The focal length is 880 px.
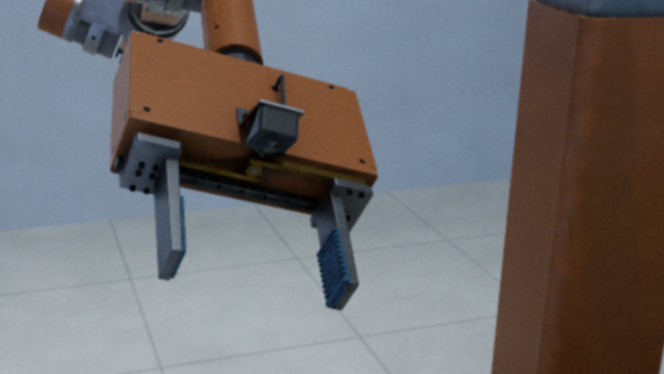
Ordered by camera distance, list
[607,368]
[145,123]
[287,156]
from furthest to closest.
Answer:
[607,368] > [287,156] > [145,123]

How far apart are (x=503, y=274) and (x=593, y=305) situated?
0.129m

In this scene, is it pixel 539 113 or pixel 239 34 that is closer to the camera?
pixel 239 34

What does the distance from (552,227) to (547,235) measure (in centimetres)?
1.6

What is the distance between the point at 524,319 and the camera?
3.128 ft

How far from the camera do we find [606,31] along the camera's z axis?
0.801 meters

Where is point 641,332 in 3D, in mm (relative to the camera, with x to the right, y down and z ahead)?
(321, 151, 920)

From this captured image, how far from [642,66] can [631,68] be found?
1.1 cm

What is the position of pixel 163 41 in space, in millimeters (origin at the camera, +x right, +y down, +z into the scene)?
(-106, -91, 549)

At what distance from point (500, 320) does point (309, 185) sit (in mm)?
548

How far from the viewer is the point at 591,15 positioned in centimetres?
80.9

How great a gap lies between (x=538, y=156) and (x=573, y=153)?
66mm

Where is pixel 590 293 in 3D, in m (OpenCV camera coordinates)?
(0.260, 0.107, 0.892)

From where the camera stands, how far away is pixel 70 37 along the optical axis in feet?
3.033

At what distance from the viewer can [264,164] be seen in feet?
1.681

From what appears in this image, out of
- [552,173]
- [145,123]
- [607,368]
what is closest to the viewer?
[145,123]

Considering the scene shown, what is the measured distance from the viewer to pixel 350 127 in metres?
0.568

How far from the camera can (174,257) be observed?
1.446ft

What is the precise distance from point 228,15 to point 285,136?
16.2cm

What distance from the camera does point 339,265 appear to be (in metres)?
0.484

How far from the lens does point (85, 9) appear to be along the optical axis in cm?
90.6

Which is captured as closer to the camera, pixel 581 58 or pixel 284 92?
pixel 284 92
